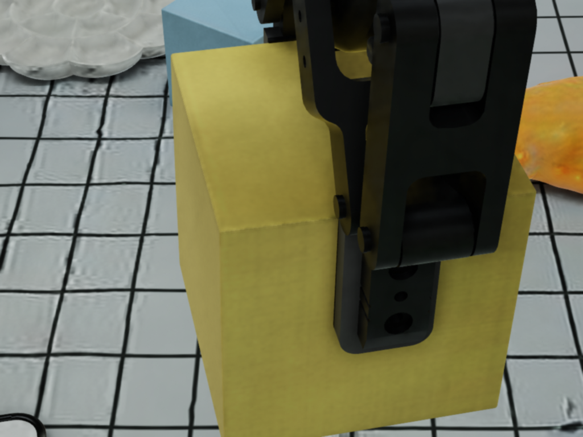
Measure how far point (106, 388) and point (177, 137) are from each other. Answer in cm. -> Roughly 32.5 cm.
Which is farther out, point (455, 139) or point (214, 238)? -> Point (214, 238).
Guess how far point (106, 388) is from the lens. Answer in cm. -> Approximately 62.5 cm.
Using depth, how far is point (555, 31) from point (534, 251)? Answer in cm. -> It's about 24.0 cm.
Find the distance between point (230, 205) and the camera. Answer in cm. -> About 27.1 cm from the camera.
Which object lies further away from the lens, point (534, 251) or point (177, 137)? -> Point (534, 251) sits farther back.
